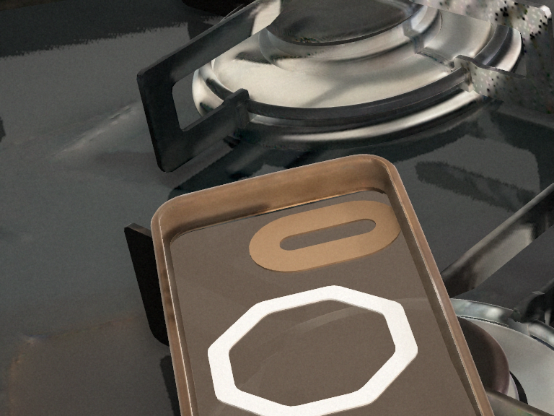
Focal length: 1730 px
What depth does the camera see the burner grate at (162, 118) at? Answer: 63.3 cm.
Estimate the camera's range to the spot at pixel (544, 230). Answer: 50.9 cm.
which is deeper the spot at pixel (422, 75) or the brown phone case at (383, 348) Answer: The spot at pixel (422, 75).
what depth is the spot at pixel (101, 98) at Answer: 71.3 cm.
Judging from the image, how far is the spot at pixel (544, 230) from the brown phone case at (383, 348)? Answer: 7.9 cm.
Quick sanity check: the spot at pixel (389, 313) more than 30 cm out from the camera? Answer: Yes.
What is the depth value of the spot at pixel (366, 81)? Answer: 65.7 cm.
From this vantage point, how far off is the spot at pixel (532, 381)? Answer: 48.7 cm.
